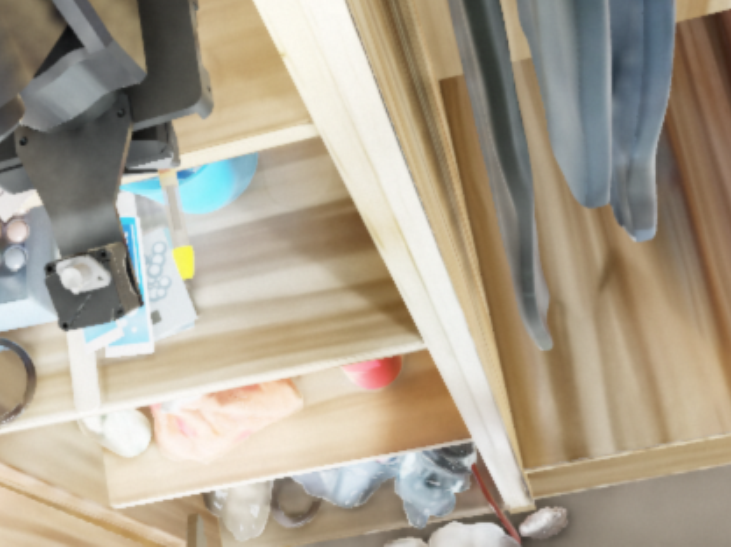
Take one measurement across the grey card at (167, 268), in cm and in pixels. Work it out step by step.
Real span ~ 8.5 cm
Edges: (162, 228), (175, 332)
Span in the image = sqrt((175 - 162)**2 + (332 - 228)**2) = 105 px
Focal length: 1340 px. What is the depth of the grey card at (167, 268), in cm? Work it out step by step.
Depth = focal length * real span / span in the image = 1340 * 8.5 / 105 = 108.5 cm
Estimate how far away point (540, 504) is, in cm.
175.6
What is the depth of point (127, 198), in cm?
104.6
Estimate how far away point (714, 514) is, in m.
1.697
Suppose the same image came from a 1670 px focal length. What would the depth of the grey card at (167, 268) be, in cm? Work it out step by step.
Depth = focal length * real span / span in the image = 1670 * 8.5 / 105 = 135.2 cm
